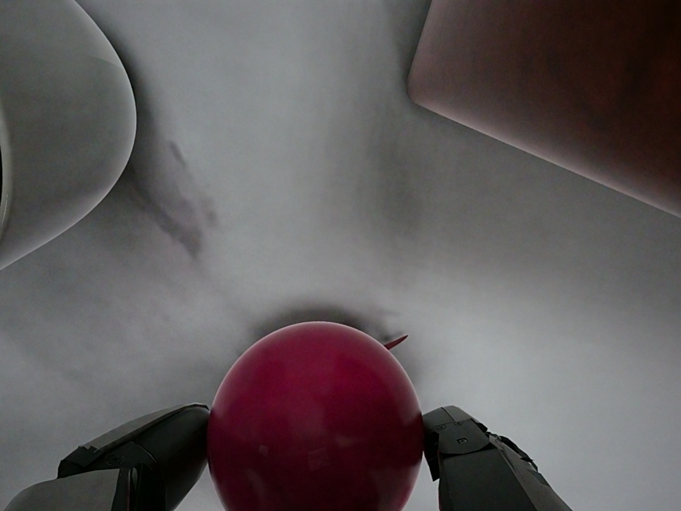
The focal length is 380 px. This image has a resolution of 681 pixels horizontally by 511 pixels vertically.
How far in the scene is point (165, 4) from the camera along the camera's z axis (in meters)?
0.139

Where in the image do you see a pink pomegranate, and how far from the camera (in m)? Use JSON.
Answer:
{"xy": [304, 437], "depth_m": 0.107}

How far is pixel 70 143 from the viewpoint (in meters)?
0.093

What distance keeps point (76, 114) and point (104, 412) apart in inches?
7.14

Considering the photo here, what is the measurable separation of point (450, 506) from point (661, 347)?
0.551 feet

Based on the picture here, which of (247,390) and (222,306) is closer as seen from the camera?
(247,390)

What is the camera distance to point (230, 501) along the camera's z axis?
115mm

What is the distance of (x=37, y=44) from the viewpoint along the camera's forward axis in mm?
83

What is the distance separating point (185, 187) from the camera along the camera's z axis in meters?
0.164

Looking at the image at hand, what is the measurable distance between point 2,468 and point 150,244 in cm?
18.5

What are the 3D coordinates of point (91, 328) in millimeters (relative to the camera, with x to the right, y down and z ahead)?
(-125, 36, 191)

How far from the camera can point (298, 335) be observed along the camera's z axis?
132 mm

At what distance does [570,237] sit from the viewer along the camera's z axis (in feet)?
0.552

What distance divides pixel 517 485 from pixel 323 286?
0.112 metres

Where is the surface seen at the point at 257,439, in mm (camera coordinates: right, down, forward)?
(-24, 53, 110)

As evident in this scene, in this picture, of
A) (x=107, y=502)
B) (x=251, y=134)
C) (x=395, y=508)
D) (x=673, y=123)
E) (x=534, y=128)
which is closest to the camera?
(x=673, y=123)

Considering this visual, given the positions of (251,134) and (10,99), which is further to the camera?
(251,134)

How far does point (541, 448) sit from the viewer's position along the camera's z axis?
0.703 ft
